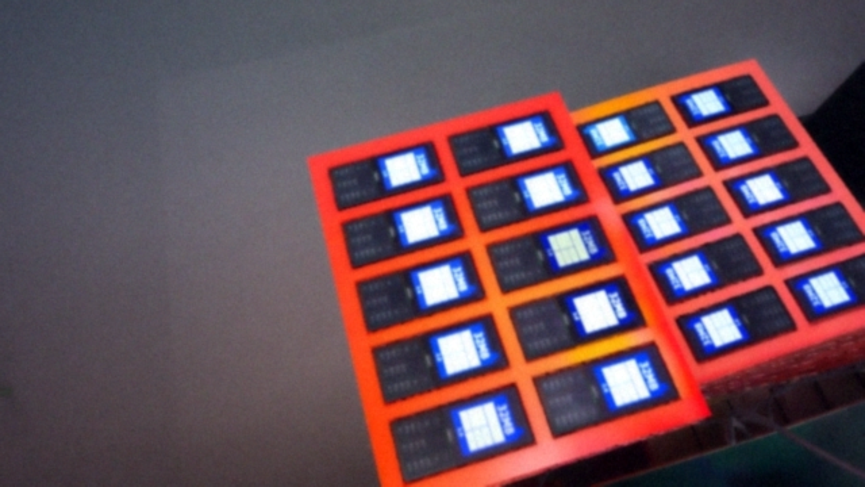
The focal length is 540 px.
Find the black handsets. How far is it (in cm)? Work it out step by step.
Location: (461, 437)
Edges: (396, 452), (526, 412)
Apparent size = sqrt((526 - 396)**2 + (452 - 412)**2) = 136 px
Real size ~ 13.4 cm
Distance = focal length * real size / apparent size = 540 * 13.4 / 136 = 53.2 cm
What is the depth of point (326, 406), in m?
1.372
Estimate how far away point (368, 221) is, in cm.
62.5
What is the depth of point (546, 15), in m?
1.869
